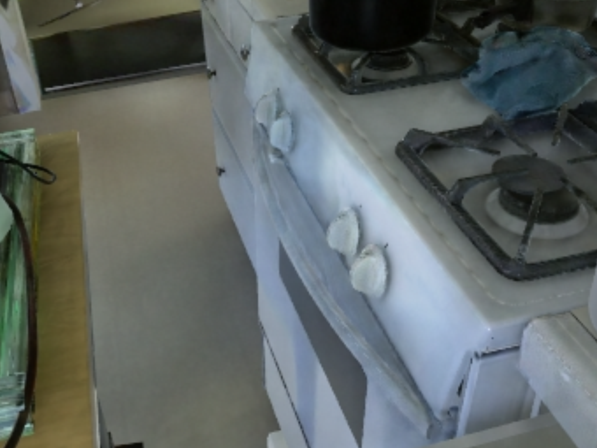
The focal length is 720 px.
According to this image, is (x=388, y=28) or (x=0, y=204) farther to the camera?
(x=388, y=28)

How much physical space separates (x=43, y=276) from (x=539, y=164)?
566 mm

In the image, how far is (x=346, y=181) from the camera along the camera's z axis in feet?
2.836

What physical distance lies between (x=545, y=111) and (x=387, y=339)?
0.353 m

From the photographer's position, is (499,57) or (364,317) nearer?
(364,317)

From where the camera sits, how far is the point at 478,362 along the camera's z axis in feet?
2.093

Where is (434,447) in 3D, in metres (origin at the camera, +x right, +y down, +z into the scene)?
(0.117, 0.194, 0.645)

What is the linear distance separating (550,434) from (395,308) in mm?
182

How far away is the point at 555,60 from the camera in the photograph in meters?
0.954

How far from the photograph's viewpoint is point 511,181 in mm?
799

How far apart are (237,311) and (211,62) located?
67.8cm

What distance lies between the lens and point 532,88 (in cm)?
93.0

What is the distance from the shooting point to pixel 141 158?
262.5cm

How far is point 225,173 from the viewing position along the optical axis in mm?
2075

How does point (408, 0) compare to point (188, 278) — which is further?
point (188, 278)

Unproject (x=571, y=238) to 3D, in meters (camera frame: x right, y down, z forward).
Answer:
(0.280, 0.014, 0.771)

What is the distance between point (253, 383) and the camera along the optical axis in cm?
176.0
